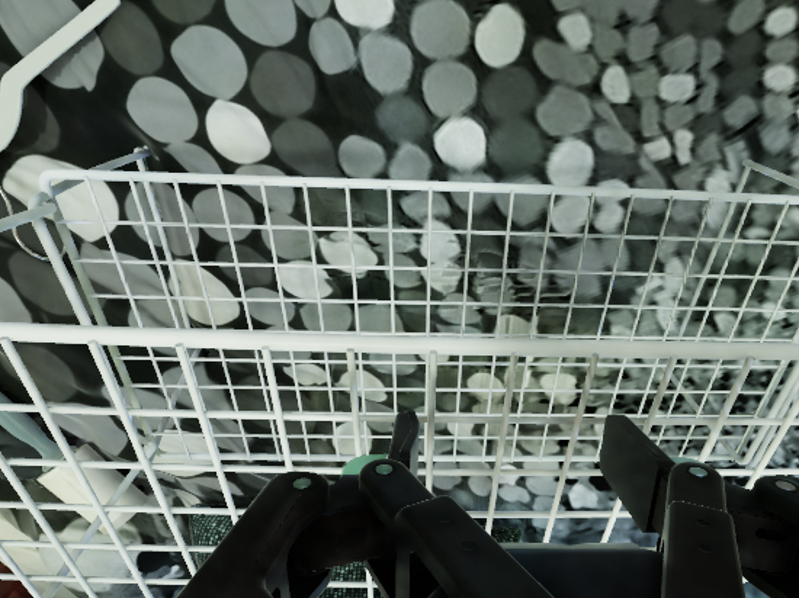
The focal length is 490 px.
pixel <661, 99> horizontal side vs hand	right
Up/down to aim the jaws at the white wire rack near <74, 174> (camera frame)	up
the white wire rack near <74, 174> left/right of gripper	left
